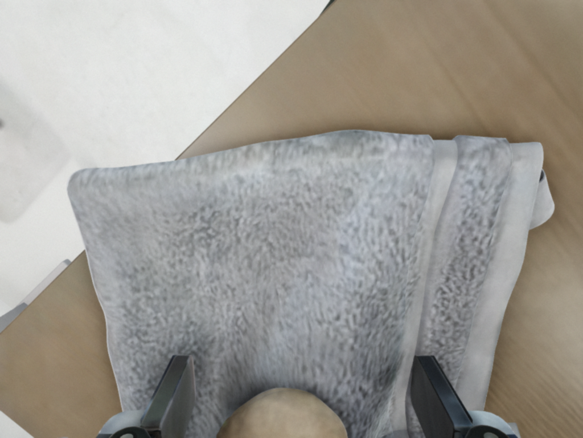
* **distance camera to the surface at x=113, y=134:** 839 mm.
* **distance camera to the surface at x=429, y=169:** 130 mm.
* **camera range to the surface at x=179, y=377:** 132 mm.
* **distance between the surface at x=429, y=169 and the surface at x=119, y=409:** 178 mm.
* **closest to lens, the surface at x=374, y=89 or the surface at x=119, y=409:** The surface at x=374, y=89.
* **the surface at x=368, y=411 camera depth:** 151 mm.
